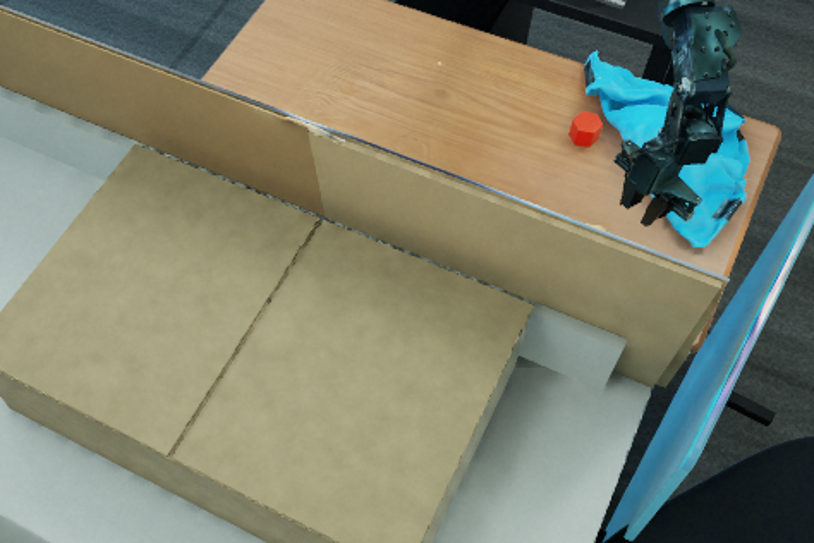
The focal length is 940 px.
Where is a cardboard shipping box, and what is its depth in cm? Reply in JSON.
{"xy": [222, 406], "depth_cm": 92.9}
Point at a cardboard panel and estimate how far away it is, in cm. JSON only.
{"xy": [631, 298], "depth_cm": 91.2}
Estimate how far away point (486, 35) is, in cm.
121.5
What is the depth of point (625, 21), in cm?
121.4
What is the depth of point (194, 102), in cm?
99.3
